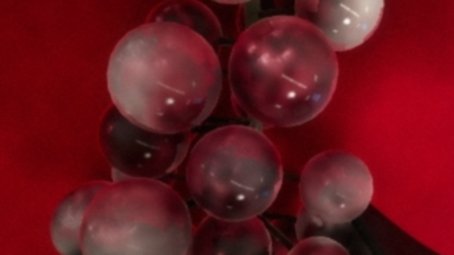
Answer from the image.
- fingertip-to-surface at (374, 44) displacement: 39 mm right; 46 mm up; 13 mm forward.
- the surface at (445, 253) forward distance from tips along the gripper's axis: 11 mm.
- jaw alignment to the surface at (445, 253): 75 mm right; 33 mm down.
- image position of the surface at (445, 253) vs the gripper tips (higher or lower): Lower.
